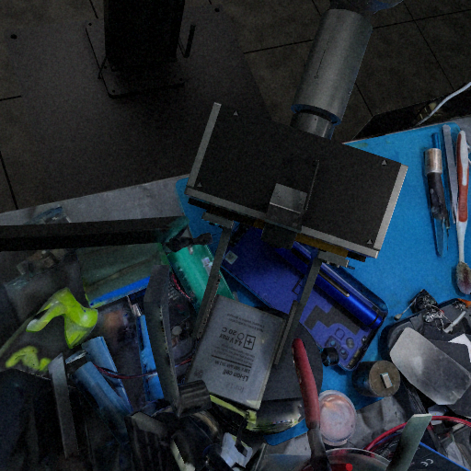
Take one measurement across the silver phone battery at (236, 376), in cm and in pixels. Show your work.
True size: about 6.5 cm
Edges: (189, 363), (265, 385)
Size in pixels = sqrt((265 - 189)^2 + (385 - 363)^2) = 79 px
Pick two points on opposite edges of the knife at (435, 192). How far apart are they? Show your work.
True size: about 12.6 cm
Edges: (431, 148), (442, 257)
Size in pixels = sqrt((442 - 431)^2 + (257 - 148)^2) = 110 px
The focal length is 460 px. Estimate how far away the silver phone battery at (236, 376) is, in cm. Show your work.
Distance from the camera = focal length * true size / size in pixels = 460 * 6.5 / 79 = 37.8 cm
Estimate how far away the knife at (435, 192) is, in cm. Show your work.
Distance from the camera = focal length * true size / size in pixels = 460 * 12.6 / 110 = 52.7 cm
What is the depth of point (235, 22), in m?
1.535
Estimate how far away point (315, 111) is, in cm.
37.1
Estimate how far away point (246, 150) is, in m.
0.365
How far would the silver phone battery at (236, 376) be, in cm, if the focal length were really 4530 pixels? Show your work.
Distance from the camera = focal length * true size / size in pixels = 4530 * 6.5 / 79 = 372.7 cm
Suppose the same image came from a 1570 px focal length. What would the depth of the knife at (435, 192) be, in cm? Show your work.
Distance from the camera = focal length * true size / size in pixels = 1570 * 12.6 / 110 = 179.8 cm
